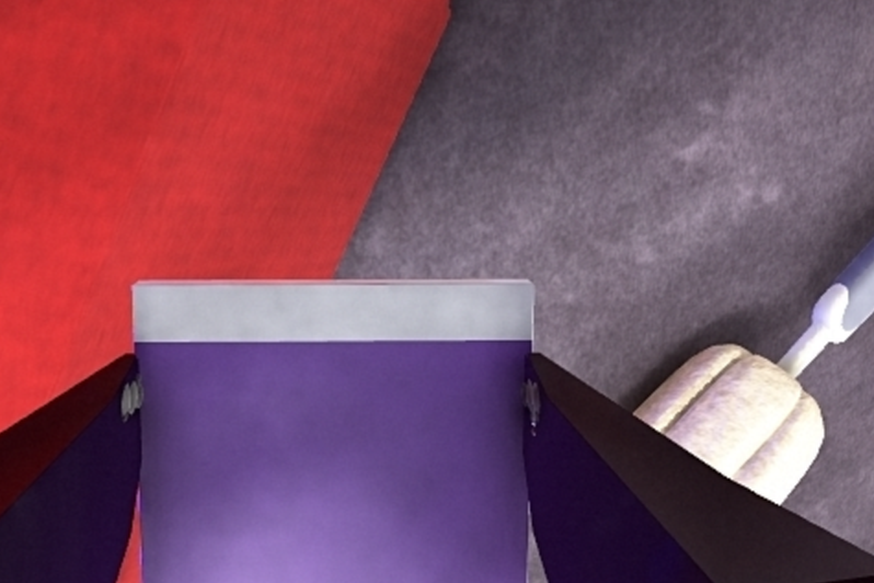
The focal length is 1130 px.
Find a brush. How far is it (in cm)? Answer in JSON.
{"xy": [744, 388], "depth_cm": 35.5}
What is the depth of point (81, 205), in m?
0.19
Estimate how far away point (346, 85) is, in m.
0.25
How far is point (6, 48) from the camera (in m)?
0.17
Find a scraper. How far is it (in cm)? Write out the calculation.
Location: (315, 504)
Edges: (140, 522), (527, 522)
Size in pixels = 527 - 140 = 387 px
Physical size ≈ 4.8 cm
Depth = focal length × physical size / size in pixels = 1130 × 4.8 / 387 = 14.0 cm
